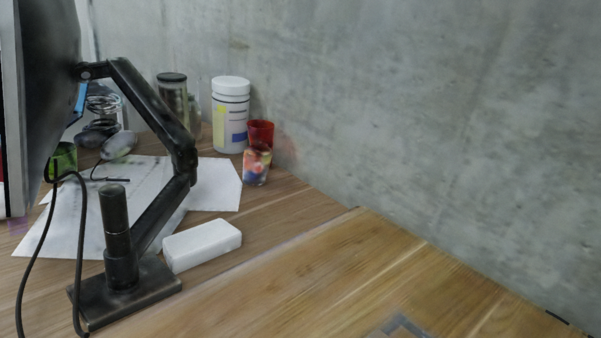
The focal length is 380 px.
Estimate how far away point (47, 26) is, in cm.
64.8
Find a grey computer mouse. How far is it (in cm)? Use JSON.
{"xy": [127, 138], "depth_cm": 109.2}
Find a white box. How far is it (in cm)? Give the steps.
Position in the image: (216, 243)
Endpoints: (164, 258), (235, 228)
Apparent span = √((235 − 164)² + (258 − 228)²) = 77 px
Real span ≈ 14.4 cm
Distance from the camera = focal length × real span / apparent span = 380 × 14.4 / 77 = 71.1 cm
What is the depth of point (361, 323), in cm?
59.6
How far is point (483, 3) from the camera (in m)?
0.639
